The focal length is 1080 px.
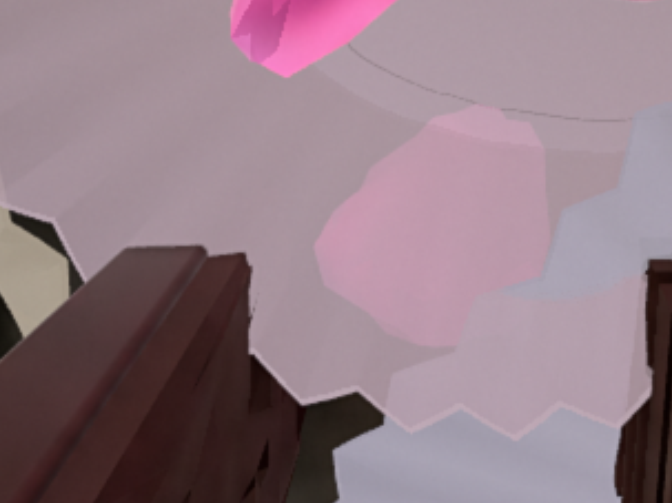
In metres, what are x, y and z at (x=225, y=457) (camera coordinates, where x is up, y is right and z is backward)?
(-0.011, -0.006, -0.056)

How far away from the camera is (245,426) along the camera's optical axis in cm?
6.2

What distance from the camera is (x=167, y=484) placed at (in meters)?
0.046

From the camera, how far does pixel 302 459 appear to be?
9.3 cm

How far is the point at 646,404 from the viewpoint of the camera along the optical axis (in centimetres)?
6.2

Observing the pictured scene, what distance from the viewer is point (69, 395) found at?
0.045 meters

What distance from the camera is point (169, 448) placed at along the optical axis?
4.6 centimetres

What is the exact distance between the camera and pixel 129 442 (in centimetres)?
4.3

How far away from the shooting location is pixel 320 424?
92mm

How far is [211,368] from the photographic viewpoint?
5.3cm
